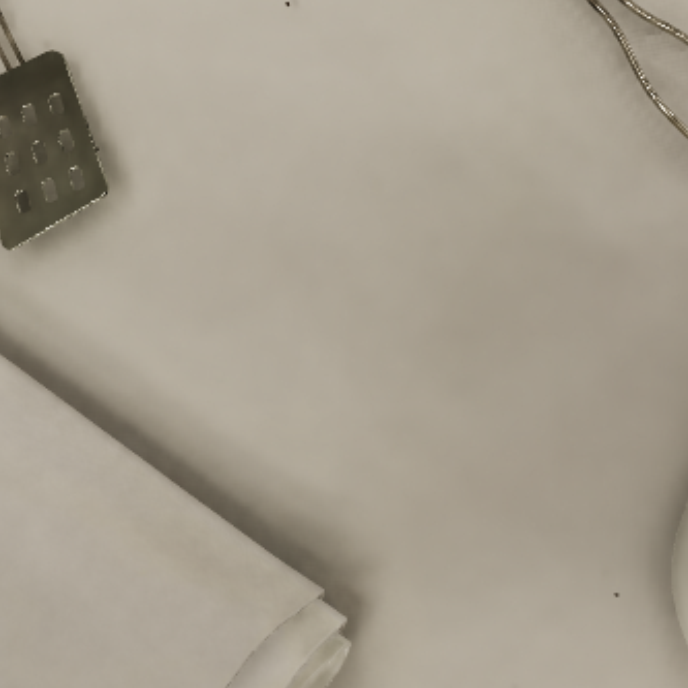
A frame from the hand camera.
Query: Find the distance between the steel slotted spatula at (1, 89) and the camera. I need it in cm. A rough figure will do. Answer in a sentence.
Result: The scene depth at the steel slotted spatula at (1, 89) is 25 cm.
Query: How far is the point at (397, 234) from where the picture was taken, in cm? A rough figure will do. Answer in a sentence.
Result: The distance from the camera to the point at (397, 234) comes out to 23 cm.
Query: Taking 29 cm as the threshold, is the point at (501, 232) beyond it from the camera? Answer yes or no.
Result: No
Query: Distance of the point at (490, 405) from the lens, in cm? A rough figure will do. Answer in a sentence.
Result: The z-distance from the camera to the point at (490, 405) is 22 cm.
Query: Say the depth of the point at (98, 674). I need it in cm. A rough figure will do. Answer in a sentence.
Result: In this image, the depth of the point at (98, 674) is roughly 21 cm.
